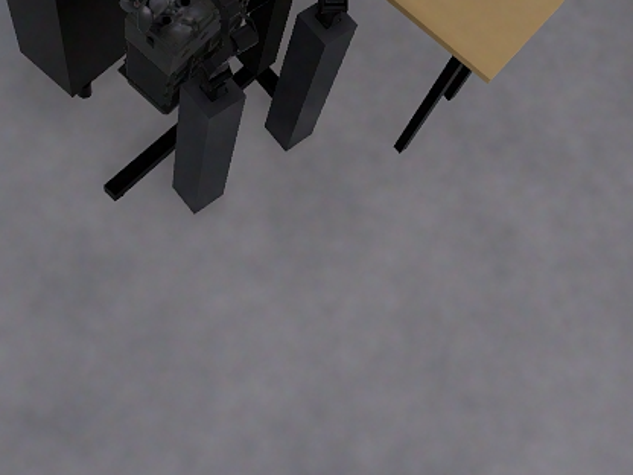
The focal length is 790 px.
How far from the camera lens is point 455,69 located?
2674 mm

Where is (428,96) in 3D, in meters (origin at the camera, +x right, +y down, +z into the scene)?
(0.409, -0.515, 2.888)

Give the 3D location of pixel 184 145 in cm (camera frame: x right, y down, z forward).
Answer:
(-43.9, -30.7, 261.7)

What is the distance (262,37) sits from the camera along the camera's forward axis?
2928 millimetres

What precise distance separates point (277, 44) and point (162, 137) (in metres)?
0.582

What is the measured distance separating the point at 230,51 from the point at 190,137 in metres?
0.591

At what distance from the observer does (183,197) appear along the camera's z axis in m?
2.994

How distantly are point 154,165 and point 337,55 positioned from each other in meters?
0.852

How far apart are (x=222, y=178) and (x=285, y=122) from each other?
34.5cm

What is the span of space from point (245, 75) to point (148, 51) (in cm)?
94.4

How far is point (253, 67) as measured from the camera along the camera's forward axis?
3141 mm

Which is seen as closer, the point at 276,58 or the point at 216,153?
the point at 216,153

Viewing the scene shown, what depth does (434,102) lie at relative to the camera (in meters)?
2.889

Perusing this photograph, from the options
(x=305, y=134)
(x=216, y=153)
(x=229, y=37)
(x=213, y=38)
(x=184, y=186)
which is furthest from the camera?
(x=305, y=134)

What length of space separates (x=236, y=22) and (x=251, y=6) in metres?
0.221

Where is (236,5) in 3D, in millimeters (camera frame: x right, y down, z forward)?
(-198, -575, 1930)

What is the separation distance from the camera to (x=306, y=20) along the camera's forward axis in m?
2.483

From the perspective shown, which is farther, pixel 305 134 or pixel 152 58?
pixel 305 134

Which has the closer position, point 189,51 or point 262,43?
point 189,51

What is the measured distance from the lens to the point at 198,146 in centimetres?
251.8

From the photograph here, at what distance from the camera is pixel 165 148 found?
2.997 metres

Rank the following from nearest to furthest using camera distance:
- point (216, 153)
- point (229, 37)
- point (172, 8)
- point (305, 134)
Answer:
point (229, 37), point (172, 8), point (216, 153), point (305, 134)

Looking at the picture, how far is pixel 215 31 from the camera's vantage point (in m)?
2.360
